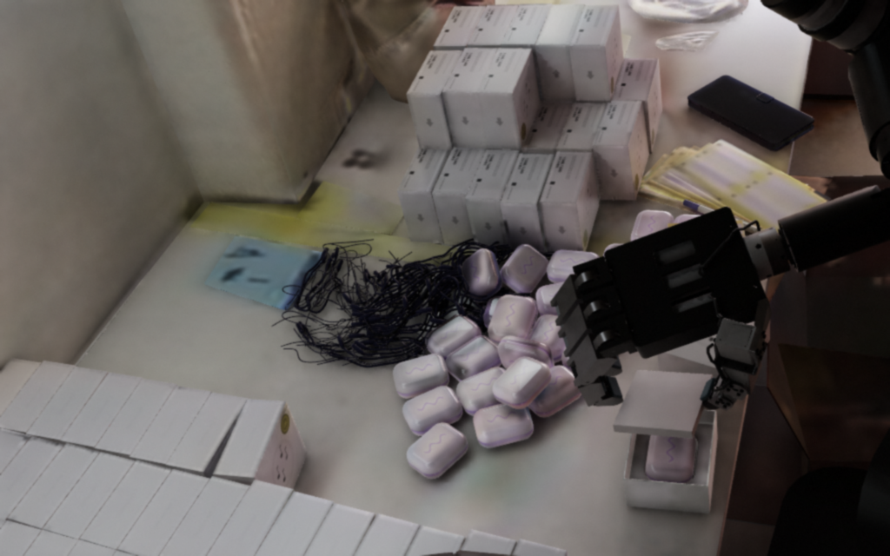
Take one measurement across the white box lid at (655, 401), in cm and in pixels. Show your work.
True size ≈ 7.9 cm
Endpoints: (624, 399), (703, 406)
Size in pixels = √((703 − 624)² + (406 − 399)²) = 79 px
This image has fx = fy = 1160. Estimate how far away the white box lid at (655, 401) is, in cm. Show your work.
Depth = focal length × true size ÷ size in pixels = 1160 × 7.9 ÷ 79 = 116.0 cm
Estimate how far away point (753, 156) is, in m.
1.525
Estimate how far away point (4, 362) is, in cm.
136.8
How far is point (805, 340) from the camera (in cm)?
185.5
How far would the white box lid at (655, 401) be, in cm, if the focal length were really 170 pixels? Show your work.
Depth = focal length × true size ÷ size in pixels = 170 × 7.9 ÷ 79 = 17.0 cm
